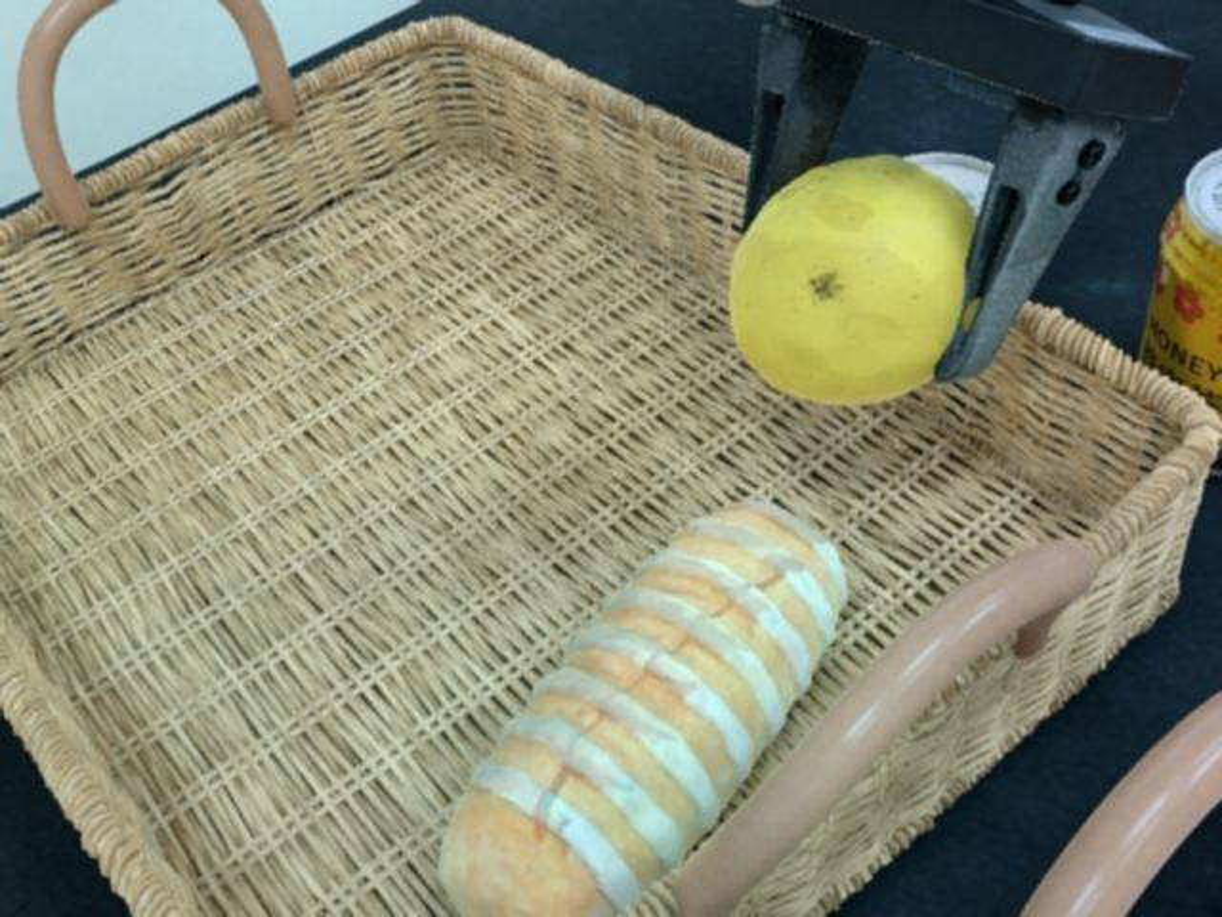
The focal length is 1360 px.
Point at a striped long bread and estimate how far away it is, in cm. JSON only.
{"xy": [707, 648], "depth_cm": 34.4}
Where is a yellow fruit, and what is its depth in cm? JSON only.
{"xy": [879, 262], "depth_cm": 33.1}
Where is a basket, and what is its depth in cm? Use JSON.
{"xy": [428, 447], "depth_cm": 47.6}
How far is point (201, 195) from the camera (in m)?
0.552
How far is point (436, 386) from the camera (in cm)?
49.7
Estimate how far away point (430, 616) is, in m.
0.423
